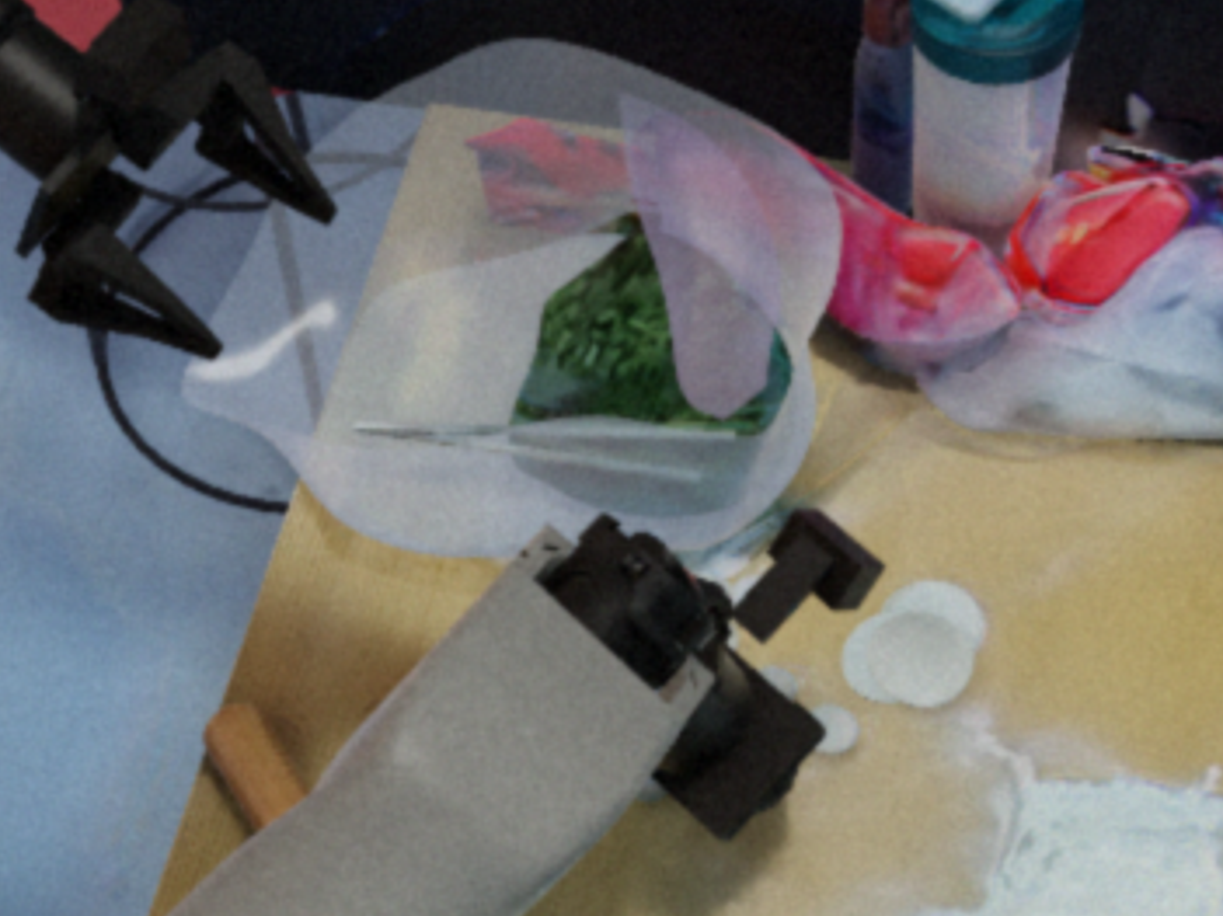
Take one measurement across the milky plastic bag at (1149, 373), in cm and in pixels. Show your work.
Real size ~ 8.7 cm
Opposite edges: (1149, 262), (1149, 437)
Apparent size = 437 - 262 = 175 px
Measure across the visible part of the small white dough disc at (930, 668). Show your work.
Real size ~ 5.1 cm
Opposite edges: (885, 623), (957, 696)
Apparent size = sqrt((957 - 885)**2 + (696 - 623)**2) = 103 px
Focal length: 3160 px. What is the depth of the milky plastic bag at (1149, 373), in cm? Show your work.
Depth = focal length * real size / apparent size = 3160 * 8.7 / 175 = 157.1 cm
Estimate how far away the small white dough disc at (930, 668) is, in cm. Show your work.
Depth = focal length * real size / apparent size = 3160 * 5.1 / 103 = 156.5 cm
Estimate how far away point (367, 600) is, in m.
1.539
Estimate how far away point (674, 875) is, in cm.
144.8
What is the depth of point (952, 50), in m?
1.495
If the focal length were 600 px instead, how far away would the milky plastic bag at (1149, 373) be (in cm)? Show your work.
Depth = focal length * real size / apparent size = 600 * 8.7 / 175 = 29.8 cm
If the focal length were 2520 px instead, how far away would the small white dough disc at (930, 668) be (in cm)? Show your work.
Depth = focal length * real size / apparent size = 2520 * 5.1 / 103 = 124.8 cm
